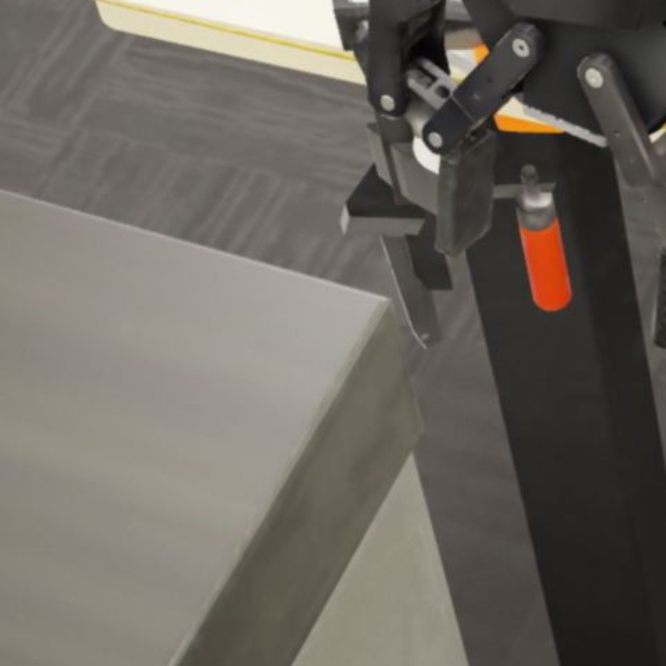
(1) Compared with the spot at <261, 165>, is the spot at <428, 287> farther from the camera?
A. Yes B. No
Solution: B.
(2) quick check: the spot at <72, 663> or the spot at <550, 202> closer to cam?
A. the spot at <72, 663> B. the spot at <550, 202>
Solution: A.
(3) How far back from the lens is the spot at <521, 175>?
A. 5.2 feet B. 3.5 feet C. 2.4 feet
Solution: A.
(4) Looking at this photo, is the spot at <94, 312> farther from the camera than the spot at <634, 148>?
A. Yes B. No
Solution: B.
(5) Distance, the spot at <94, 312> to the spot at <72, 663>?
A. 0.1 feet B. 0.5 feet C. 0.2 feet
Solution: C.
